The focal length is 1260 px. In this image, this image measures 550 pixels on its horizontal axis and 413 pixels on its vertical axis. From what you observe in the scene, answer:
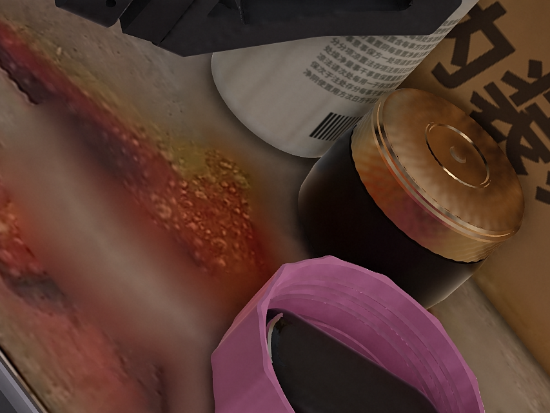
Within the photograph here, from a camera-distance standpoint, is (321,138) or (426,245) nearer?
(426,245)

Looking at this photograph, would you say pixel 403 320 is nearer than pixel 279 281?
No

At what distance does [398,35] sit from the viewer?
1.130 feet

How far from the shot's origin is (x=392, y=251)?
1.111ft

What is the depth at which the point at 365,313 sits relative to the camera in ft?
1.09

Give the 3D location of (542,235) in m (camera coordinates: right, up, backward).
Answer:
(0.080, -0.009, -0.375)

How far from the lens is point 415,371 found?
0.33m

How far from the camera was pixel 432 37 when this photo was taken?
1.149 feet

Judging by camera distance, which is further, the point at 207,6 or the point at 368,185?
the point at 368,185

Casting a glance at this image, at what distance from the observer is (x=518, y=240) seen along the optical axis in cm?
38.0

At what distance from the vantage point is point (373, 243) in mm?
340

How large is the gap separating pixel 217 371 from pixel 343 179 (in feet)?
0.24

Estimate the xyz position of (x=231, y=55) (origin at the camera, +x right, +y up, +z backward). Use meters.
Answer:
(-0.013, 0.045, -0.370)

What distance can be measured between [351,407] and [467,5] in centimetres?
11.8

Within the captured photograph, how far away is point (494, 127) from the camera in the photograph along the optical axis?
0.38 meters

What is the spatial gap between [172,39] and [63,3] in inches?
1.15

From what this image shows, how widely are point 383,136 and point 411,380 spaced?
2.57 inches

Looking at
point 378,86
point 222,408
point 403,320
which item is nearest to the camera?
point 222,408

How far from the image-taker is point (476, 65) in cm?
37.7

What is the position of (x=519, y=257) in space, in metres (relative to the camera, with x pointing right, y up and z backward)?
(0.074, -0.016, -0.381)

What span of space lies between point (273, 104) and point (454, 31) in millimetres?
61

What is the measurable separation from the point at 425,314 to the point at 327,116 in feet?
0.23

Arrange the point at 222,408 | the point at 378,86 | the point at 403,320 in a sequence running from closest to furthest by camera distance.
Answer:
the point at 222,408
the point at 403,320
the point at 378,86
